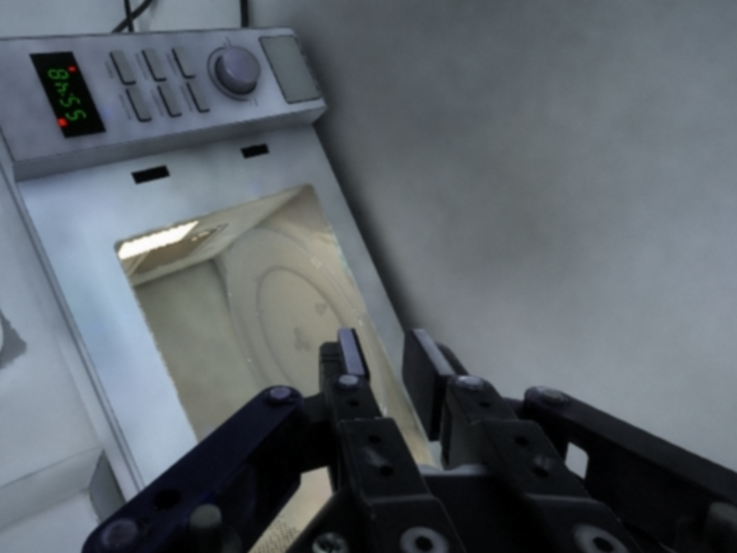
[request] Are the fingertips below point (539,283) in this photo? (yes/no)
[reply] Yes
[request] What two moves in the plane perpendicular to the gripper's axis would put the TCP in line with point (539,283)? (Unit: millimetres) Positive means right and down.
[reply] [131, 13]
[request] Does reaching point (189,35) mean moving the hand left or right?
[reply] left
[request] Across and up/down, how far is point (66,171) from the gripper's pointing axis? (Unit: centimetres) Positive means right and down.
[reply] [-18.0, -6.0]
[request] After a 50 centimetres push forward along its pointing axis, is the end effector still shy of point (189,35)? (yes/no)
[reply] No
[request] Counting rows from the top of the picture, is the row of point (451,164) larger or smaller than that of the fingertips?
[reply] Smaller
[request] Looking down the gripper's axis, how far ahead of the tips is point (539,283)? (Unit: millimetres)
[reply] 130
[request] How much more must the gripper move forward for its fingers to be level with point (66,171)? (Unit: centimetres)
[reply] 13.9
